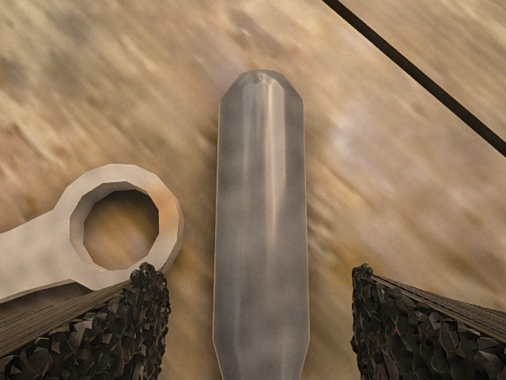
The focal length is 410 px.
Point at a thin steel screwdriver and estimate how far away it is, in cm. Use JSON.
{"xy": [250, 207], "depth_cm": 9.7}
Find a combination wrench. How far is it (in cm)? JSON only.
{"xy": [28, 264], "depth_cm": 10.9}
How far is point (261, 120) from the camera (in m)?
0.102
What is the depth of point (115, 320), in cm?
7.0
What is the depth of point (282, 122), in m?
0.103
